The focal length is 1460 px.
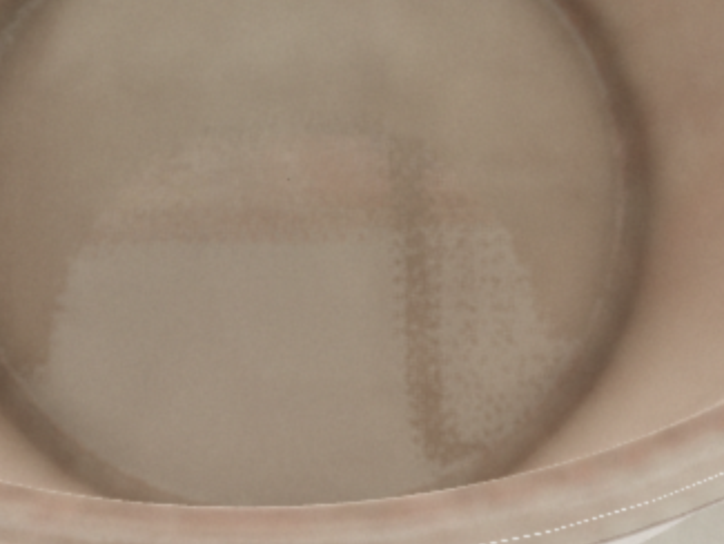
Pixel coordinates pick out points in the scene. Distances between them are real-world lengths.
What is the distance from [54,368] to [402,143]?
0.039m

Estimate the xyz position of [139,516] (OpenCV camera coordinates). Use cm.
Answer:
(-0.8, 0.8, 4.9)

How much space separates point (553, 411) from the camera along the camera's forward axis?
0.133 m

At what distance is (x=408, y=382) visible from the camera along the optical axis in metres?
0.133

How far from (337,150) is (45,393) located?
0.116ft

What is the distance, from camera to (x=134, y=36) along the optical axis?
14.2cm

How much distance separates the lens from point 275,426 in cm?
13.2

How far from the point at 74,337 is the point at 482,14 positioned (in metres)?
0.050

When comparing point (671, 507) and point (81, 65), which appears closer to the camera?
point (671, 507)

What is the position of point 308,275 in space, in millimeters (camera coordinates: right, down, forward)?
(-5, 0, 136)

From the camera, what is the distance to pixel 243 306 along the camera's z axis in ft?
0.442

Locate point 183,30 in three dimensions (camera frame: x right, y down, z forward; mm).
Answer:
(-17, -24, 142)

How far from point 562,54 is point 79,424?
0.058m

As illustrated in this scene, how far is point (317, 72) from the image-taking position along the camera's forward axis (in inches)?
5.56

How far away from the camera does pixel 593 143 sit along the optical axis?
0.141m

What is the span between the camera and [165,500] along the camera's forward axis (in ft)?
0.425

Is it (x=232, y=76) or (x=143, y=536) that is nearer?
(x=143, y=536)

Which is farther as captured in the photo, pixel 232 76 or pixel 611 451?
pixel 232 76

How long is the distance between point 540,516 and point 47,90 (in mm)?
101

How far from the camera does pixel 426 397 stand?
13.3 cm
